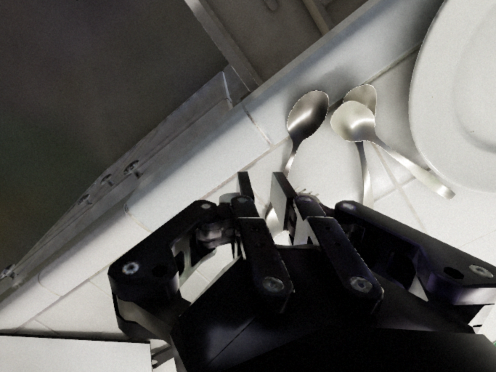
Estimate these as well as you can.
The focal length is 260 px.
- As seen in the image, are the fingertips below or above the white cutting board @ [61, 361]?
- above
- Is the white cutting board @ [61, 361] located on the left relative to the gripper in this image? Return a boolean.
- true
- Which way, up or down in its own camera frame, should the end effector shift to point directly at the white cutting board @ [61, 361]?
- down
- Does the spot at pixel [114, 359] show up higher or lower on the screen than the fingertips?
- lower
